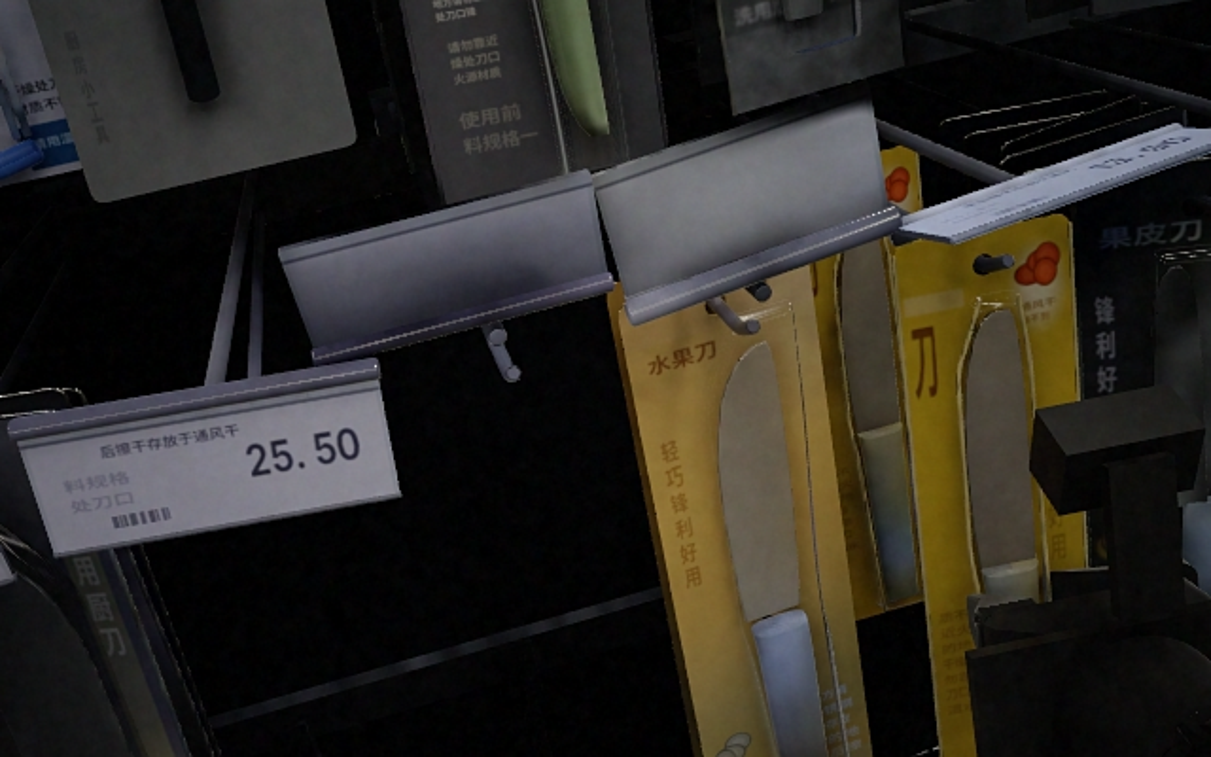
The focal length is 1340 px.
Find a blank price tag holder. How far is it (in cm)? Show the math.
Pixel: (791, 169)
Endpoints: (611, 251), (881, 157)
Apparent size = √((881 - 611)² + (251 - 157)²) = 286 px
Actual size ≈ 8.5 cm
Depth = focal length · actual size / apparent size = 1340 · 8.5 / 286 = 39.8 cm
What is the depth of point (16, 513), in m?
0.476
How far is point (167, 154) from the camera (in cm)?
45.5
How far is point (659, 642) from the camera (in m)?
0.982
